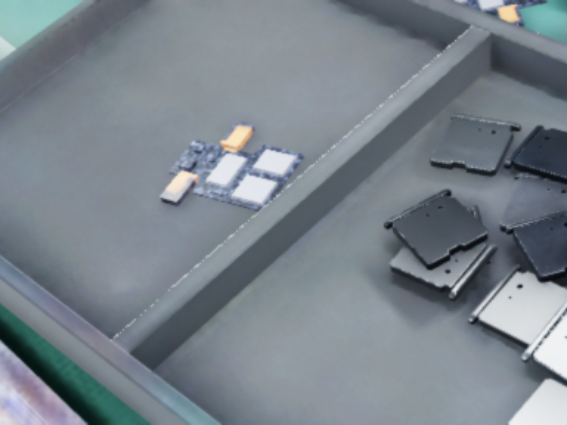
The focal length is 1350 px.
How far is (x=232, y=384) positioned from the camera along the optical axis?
2.154 feet

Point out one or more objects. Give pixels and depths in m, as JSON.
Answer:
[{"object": "circuit board", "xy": [265, 173], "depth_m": 0.759}]

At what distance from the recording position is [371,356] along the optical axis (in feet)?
2.143

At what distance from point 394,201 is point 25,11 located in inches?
13.73

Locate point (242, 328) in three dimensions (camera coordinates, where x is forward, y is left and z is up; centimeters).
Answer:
(68.1, 2.1, -5.9)

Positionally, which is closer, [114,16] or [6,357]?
[6,357]

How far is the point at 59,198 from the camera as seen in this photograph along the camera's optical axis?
778 mm

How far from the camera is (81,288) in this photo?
2.370ft

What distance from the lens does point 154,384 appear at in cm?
63.3

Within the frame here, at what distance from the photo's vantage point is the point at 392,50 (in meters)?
0.818

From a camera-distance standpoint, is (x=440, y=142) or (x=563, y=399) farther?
(x=440, y=142)

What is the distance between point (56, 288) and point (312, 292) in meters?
0.142

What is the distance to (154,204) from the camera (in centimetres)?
75.9

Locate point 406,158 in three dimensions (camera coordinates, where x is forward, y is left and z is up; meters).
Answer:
(0.748, -0.069, 0.030)

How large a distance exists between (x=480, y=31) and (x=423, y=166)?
0.095 meters

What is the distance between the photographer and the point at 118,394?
0.671 meters

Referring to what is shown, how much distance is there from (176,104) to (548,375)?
0.306 metres

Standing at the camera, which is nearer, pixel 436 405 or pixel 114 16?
pixel 436 405
